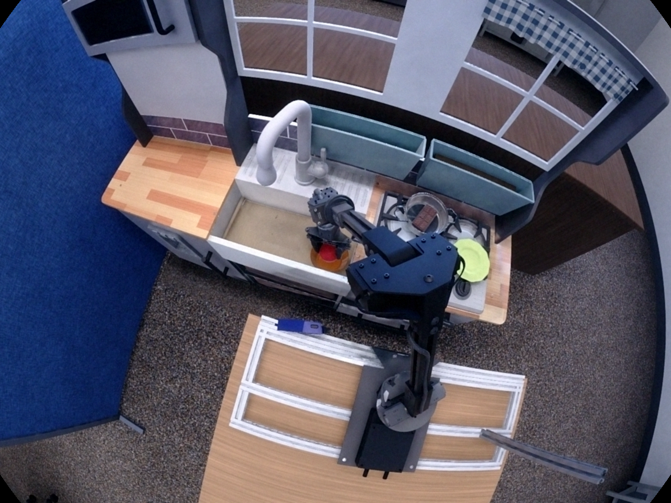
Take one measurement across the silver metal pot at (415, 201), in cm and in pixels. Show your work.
True span: about 9.7 cm
Edges: (407, 201), (444, 229)
Apparent span = sqrt((444 - 407)^2 + (229 - 201)^2) = 46 px
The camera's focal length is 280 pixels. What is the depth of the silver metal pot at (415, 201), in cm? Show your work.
Distance = focal length * true span / apparent span = 280 * 9.7 / 46 = 59.0 cm
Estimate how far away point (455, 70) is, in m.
0.332
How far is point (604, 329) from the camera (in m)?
1.099
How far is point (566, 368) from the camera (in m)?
1.020
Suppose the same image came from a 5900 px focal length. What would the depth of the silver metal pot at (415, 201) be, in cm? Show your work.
Distance = focal length * true span / apparent span = 5900 * 9.7 / 46 = 1244.1 cm
